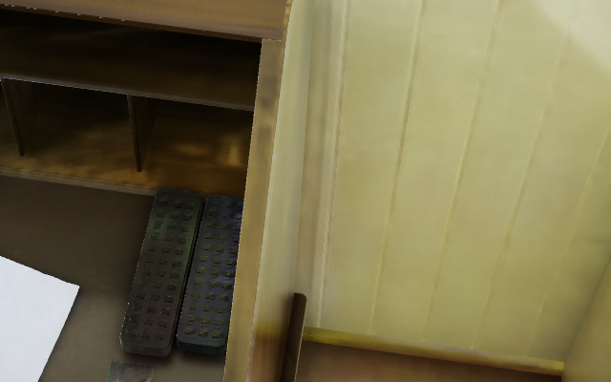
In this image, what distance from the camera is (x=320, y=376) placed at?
205.8 cm

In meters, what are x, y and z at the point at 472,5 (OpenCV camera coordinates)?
(0.185, -0.207, 1.428)

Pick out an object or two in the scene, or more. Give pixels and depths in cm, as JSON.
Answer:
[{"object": "remote control", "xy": [166, 275], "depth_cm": 120.1}]

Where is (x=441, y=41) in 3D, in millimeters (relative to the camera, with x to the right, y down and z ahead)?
(157, -173, 1483)

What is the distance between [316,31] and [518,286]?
1.966ft

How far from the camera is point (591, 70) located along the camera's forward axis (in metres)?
1.488

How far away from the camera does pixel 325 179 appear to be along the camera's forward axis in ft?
5.714

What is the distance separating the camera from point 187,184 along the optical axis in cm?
127.9

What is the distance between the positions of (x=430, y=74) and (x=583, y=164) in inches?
9.95

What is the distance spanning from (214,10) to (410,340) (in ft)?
3.624

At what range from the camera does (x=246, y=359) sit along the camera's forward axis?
1.125 metres

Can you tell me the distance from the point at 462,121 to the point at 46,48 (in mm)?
594

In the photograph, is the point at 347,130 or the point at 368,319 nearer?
the point at 347,130

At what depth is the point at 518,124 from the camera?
5.210ft

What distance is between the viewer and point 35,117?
1.315 metres

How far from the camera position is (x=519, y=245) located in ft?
5.936

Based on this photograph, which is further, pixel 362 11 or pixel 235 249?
pixel 362 11

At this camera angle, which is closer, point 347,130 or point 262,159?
point 262,159
